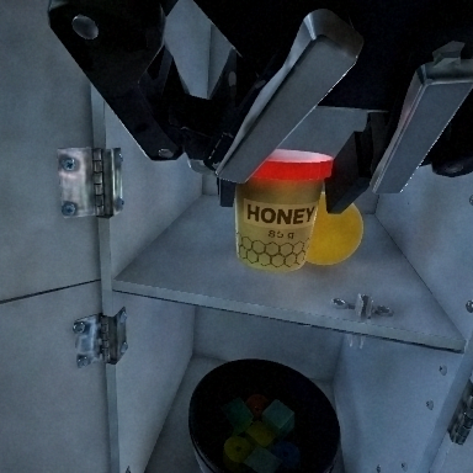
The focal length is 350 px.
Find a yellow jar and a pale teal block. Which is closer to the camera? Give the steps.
Yellow jar: at (270, 211), depth ≈ 15.9 cm
Pale teal block: at (277, 413), depth ≈ 44.5 cm
Depths: 15.9 < 44.5
Closer to the camera: yellow jar
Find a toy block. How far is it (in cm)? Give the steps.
Position in the image: (228, 419)
Opposite edges: (220, 426), (248, 408)
Apparent size = √((248 - 220)² + (426 - 408)²) = 33 px
Real size ≈ 4.5 cm
Depth = focal length · real size / apparent size = 350 · 4.5 / 33 = 47.7 cm
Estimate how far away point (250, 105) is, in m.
0.09
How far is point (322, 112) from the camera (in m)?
0.44
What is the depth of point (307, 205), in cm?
16.0
